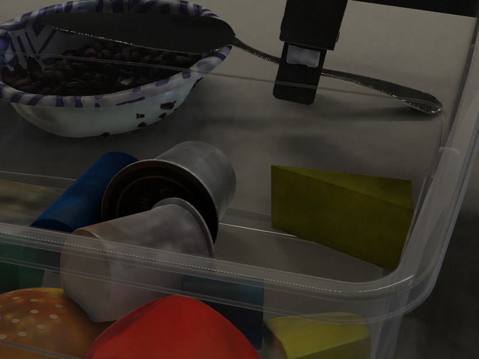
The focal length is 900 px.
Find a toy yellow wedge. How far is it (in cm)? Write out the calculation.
Position in the image: (351, 209)
Endpoints: (335, 250), (344, 172)
Size in pixels = √((344 − 335)² + (250 − 172)²) = 79 px
Physical size ≈ 3.4 cm
Depth = focal length × physical size / size in pixels = 900 × 3.4 / 79 = 38.7 cm
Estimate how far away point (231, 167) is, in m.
0.396
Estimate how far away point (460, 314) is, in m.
0.351
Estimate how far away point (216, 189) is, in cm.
37.3
